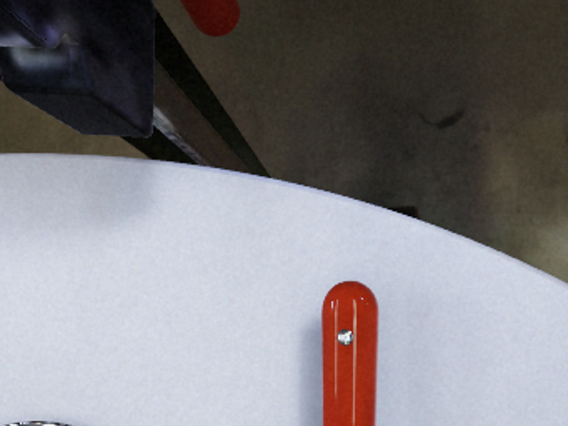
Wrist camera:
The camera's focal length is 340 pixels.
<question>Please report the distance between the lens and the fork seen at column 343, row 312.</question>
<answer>3.6 inches</answer>
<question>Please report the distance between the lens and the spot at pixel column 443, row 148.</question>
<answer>34.1 inches</answer>
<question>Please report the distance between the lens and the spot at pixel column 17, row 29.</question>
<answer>3.5 inches</answer>
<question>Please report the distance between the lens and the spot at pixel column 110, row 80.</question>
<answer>4.1 inches</answer>
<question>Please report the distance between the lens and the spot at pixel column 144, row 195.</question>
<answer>6.0 inches</answer>
